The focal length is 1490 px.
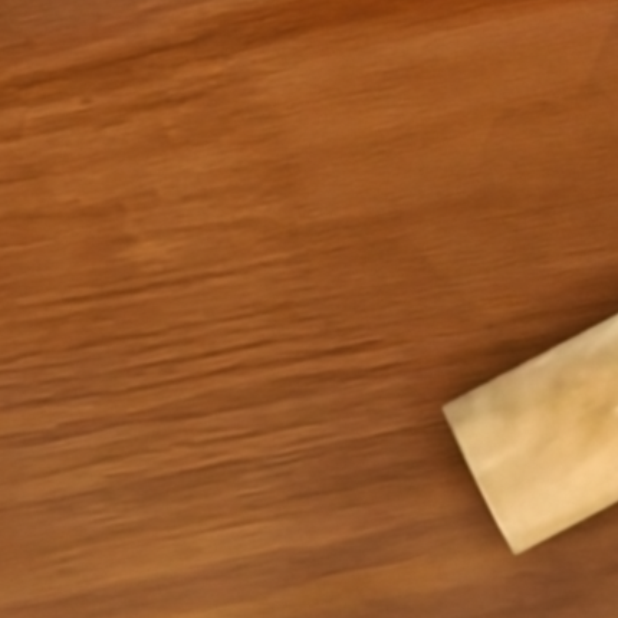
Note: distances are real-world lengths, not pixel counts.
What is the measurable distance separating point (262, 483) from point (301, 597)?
0.082ft

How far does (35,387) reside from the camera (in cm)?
32.1

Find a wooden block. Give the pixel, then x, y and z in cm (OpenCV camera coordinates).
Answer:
(617,443), at (5.8, 2.5, 27.9)

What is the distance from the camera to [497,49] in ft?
1.029

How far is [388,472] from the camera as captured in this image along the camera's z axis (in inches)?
12.34

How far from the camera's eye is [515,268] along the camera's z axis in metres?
0.312

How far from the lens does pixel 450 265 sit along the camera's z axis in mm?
313

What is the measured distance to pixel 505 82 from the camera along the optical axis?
12.34 inches

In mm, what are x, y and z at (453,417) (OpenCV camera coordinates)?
(28, 21, 286)

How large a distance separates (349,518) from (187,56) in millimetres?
104

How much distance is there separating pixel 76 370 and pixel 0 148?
1.97 inches

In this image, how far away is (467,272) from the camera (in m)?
0.313

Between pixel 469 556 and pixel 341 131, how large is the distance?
0.306 feet

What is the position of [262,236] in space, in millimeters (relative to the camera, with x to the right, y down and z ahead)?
(-10, -15, 317)

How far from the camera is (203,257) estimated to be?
12.52 inches
